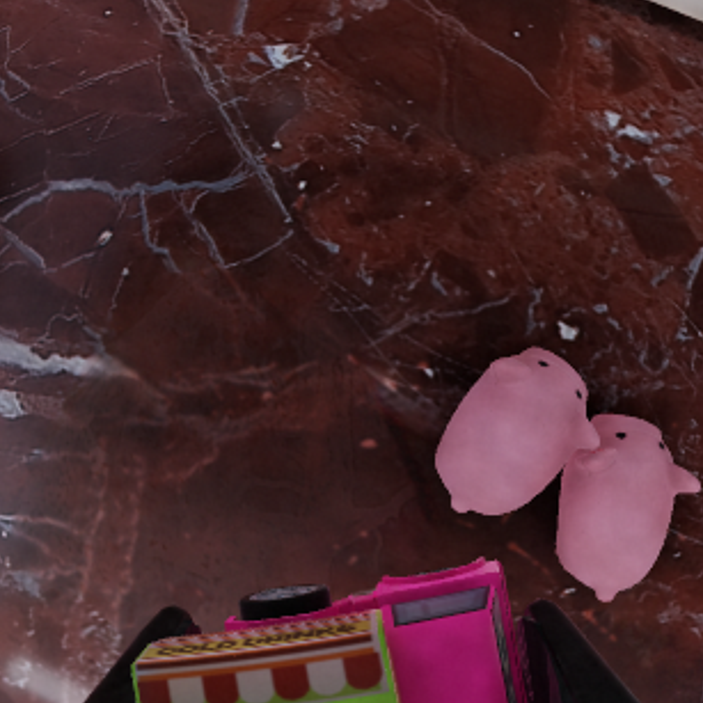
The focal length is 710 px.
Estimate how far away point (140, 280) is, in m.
0.193
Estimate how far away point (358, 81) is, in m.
0.210
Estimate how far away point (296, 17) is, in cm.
21.3
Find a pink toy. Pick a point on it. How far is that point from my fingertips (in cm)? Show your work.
Where the fingertips would meet: pixel (356, 647), depth ≈ 9.6 cm
Pink toy: pixel (509, 427), depth ≈ 16.7 cm
Ahead = object depth − fingertip depth = 16.7 − 9.6 = 7.1 cm
Right of the fingertips ≈ 3.2 cm
Down from the fingertips ≈ -2.3 cm
Distance = √(ahead² + right² + down²) = √(7.1² + 3.2² + (-2.3)²) = 8.1 cm
